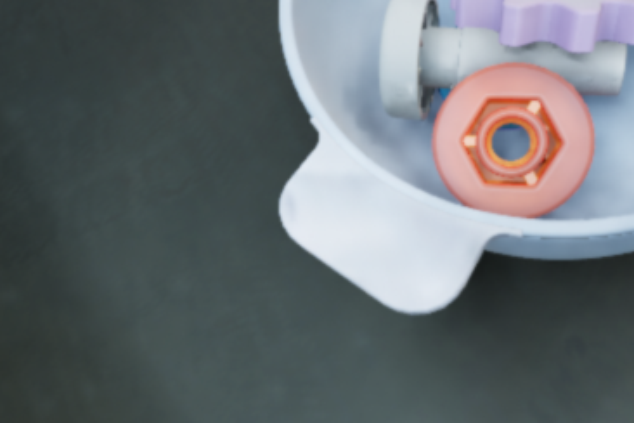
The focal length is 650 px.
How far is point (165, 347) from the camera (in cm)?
17.8
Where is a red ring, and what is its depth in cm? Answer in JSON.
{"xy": [555, 108], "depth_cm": 14.8}
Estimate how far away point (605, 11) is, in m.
0.146
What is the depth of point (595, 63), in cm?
14.9
